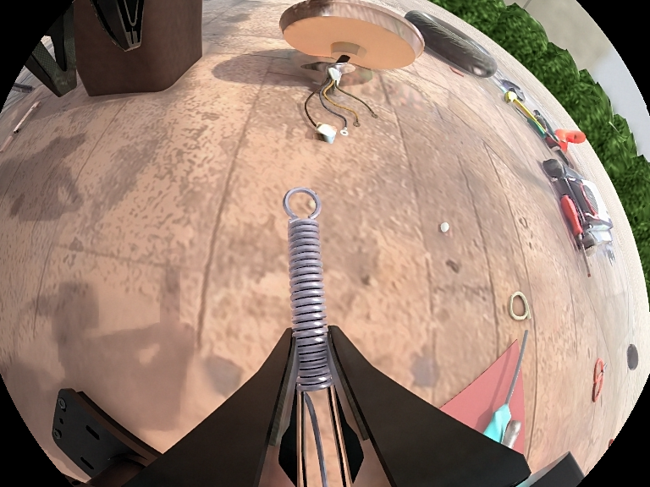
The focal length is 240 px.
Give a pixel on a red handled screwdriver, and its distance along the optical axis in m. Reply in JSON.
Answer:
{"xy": [570, 216], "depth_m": 0.361}

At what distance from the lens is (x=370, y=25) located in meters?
0.20

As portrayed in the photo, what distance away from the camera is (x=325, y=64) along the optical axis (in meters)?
0.27

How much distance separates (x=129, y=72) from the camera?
191mm

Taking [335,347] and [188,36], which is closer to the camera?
[335,347]

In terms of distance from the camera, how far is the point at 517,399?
18.7 centimetres

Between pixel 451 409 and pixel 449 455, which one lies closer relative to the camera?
pixel 449 455

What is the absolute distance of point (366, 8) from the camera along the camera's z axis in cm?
17.4

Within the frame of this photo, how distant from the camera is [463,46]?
0.48 m

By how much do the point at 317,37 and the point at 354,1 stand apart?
0.10 meters

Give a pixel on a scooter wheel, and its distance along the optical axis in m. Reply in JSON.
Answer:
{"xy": [470, 62], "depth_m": 0.516}

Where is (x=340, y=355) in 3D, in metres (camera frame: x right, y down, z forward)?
(0.005, 0.033, 0.065)

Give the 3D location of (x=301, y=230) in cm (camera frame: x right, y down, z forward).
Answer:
(-0.9, -0.5, 9.2)

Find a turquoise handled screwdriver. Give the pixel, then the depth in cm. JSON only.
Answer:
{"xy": [496, 431], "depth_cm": 14.7}

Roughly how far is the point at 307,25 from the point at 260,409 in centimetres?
36.1

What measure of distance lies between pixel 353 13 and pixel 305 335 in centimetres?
30.9

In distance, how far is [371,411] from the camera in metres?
0.04

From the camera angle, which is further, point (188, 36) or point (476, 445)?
point (188, 36)

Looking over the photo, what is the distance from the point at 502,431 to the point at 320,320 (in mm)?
256

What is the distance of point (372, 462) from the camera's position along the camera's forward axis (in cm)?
2.9
